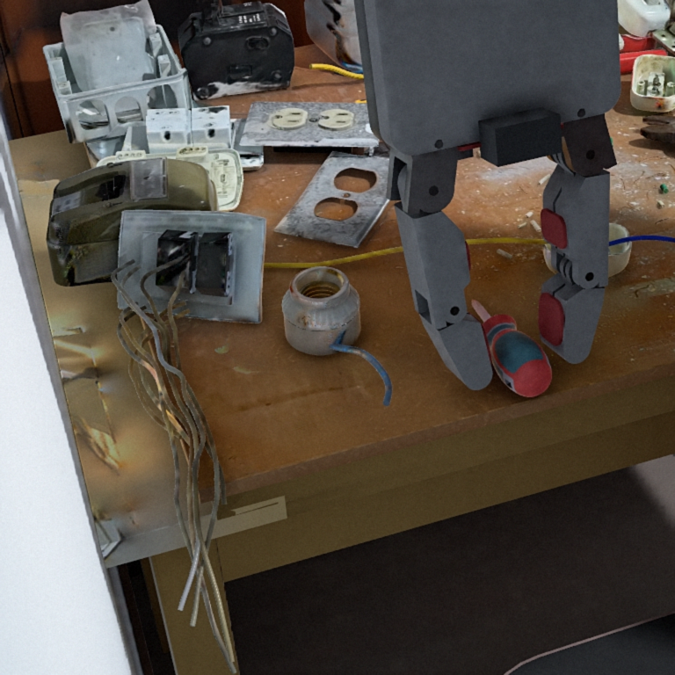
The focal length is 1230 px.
The distance from the camera to the black circuit breaker near <207, 50> is 1082 mm.
Along the camera's viewing axis, the gray switch plate near <228, 267> is 836 mm out.
The lamp socket near <321, 302> lies at roughly 802 mm from the camera.
The direct distance between the lamp socket near <321, 302> and the surface at <397, 183> works out to 113 mm.
Measured from the camera, the surface at <54, 551> is 262 mm away.
The surface at <252, 381> is at a depth of 808 mm.
The actual distance between the gray switch plate near <228, 267> and the black circuit breaker near <207, 50> is close to 322 mm.
The segment joining the surface at <656, 259> and the gray metal cover plate near <357, 230> has a length of 221 mm.
